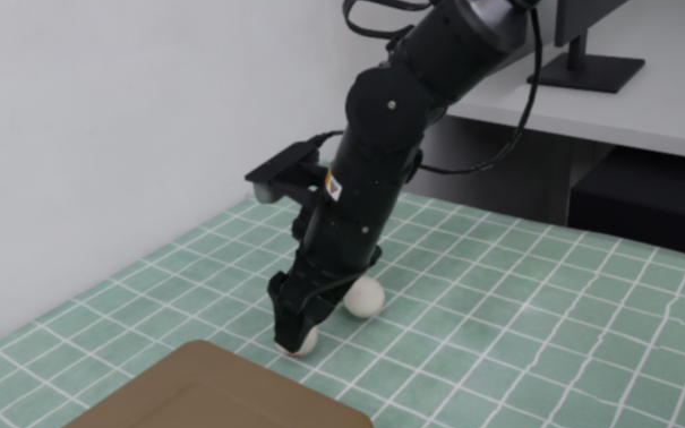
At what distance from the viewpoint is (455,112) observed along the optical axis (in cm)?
131.9

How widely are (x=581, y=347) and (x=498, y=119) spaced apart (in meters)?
0.686

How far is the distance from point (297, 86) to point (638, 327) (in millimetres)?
567

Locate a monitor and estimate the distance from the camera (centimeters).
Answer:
[571, 19], 117.4 centimeters

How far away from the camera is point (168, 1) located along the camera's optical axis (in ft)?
2.618

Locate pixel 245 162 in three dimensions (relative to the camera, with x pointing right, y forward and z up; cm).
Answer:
(-13.1, 96.3, 6.9)

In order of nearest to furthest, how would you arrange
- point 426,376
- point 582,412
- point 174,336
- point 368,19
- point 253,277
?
point 582,412 < point 426,376 < point 174,336 < point 253,277 < point 368,19

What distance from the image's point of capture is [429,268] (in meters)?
0.786

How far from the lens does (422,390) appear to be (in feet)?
2.002

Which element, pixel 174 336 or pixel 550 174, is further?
pixel 550 174

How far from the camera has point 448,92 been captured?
0.467 meters

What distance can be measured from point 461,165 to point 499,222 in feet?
2.261

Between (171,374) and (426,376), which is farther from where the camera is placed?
(426,376)

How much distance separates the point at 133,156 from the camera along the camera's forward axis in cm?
80.4

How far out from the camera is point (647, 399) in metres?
0.585

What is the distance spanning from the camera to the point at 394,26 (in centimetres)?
120.1

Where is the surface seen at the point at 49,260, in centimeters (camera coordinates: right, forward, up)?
(-30.4, 74.2, -4.9)

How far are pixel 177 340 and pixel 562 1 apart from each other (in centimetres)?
81.3
